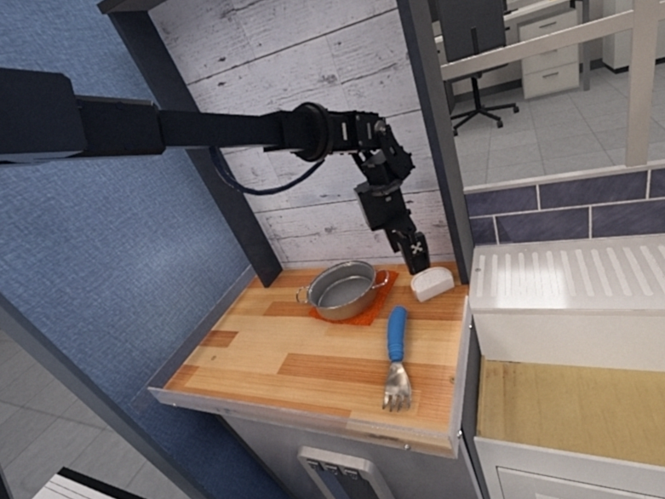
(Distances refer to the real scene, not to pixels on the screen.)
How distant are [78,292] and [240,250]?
0.26m

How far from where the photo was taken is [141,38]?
456 millimetres

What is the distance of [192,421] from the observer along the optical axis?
55.4 cm

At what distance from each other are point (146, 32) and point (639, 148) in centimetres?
62.8

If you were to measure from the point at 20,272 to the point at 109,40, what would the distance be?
0.32m

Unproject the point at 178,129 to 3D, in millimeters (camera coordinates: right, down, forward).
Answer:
(-86, -70, 203)

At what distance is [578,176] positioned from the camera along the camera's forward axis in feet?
1.25

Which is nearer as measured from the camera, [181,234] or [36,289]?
[36,289]

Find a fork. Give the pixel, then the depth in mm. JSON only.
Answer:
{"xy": [400, 387], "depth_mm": 360}

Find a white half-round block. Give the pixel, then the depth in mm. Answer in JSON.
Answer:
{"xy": [438, 278], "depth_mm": 451}

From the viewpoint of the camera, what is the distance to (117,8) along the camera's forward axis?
1.395 ft

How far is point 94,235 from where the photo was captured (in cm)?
45.5

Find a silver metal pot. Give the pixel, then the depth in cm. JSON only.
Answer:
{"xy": [343, 294], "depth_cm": 52.0}

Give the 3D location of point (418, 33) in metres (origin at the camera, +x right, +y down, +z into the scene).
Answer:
(0.086, -0.210, 0.307)

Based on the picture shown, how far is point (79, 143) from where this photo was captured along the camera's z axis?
141mm

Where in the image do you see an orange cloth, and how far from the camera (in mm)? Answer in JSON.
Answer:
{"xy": [381, 292], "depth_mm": 492}

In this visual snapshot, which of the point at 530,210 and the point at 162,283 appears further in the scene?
the point at 162,283

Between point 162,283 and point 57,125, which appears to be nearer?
point 57,125

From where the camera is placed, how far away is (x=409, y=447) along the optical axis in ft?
1.02

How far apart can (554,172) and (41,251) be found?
6.535 ft

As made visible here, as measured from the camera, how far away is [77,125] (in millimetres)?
140
